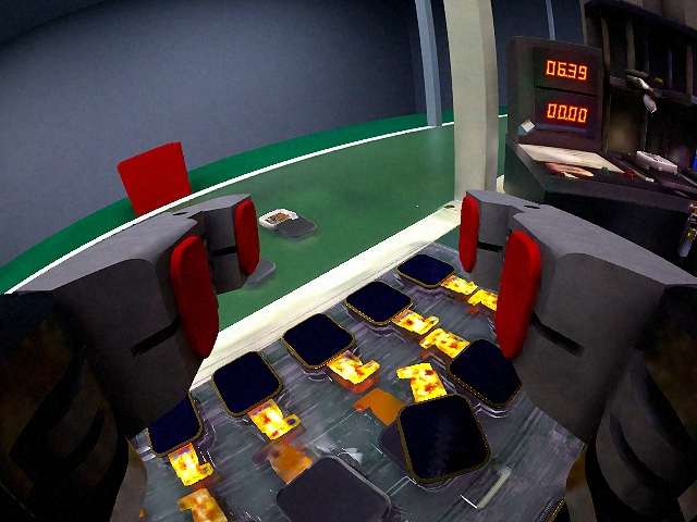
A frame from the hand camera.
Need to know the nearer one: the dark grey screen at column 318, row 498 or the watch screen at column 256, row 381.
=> dark grey screen
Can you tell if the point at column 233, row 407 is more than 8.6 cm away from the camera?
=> Yes.
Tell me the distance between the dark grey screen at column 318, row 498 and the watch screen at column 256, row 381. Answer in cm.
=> 7.5
